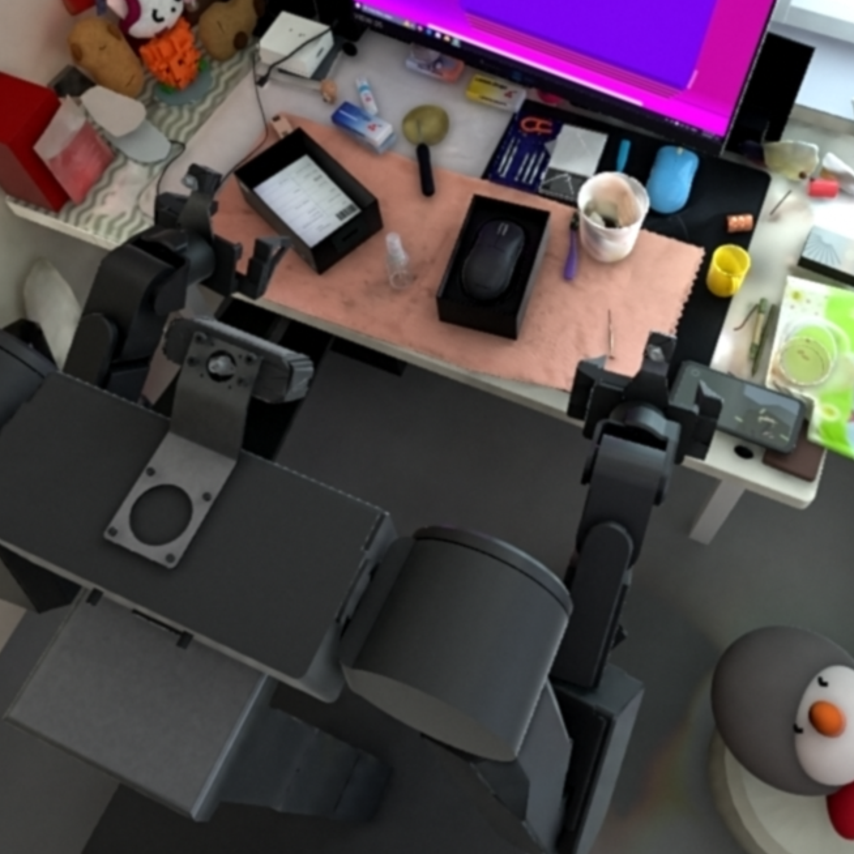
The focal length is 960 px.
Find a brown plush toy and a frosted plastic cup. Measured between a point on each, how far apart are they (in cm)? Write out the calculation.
Brown plush toy: at (90, 37), depth ≈ 136.0 cm
Frosted plastic cup: at (620, 213), depth ≈ 131.8 cm
Difference across the image ≈ 78.8 cm
Depth difference = 136.0 - 131.8 = 4.2 cm
Distance = √(difference across the image² + depth difference²) = √(78.8² + 4.2²) = 78.9 cm
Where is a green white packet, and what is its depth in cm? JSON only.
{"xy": [820, 310], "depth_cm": 127.0}
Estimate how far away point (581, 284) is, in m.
1.320
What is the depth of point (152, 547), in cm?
59.8
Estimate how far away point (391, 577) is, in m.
0.620
